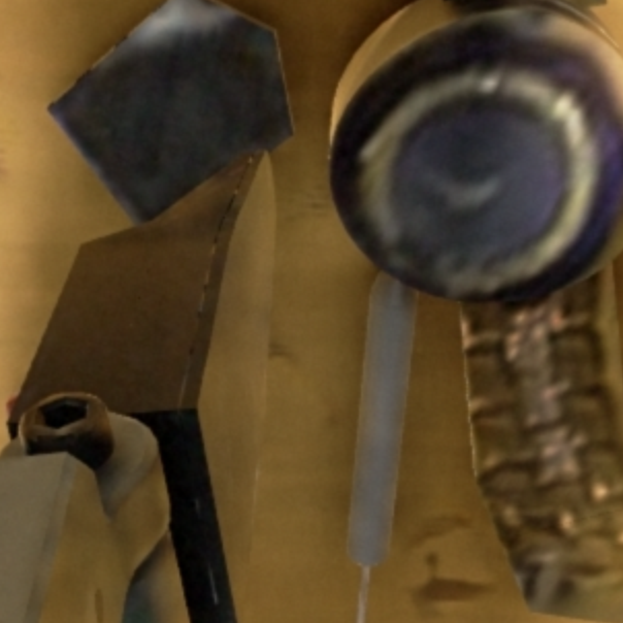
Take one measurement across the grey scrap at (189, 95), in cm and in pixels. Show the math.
True size: about 2.7 cm
Opposite edges: (92, 170), (276, 31)
Size in the image = sqrt((276 - 92)^2 + (170 - 31)^2) = 231 px
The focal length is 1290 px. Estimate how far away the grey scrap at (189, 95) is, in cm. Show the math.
Depth = focal length * true size / size in the image = 1290 * 2.7 / 231 = 15.1 cm
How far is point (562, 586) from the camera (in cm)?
17.9
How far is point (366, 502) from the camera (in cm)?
16.9
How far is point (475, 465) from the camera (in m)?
0.17
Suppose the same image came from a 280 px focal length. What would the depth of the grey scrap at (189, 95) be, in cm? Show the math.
Depth = focal length * true size / size in the image = 280 * 2.7 / 231 = 3.3 cm
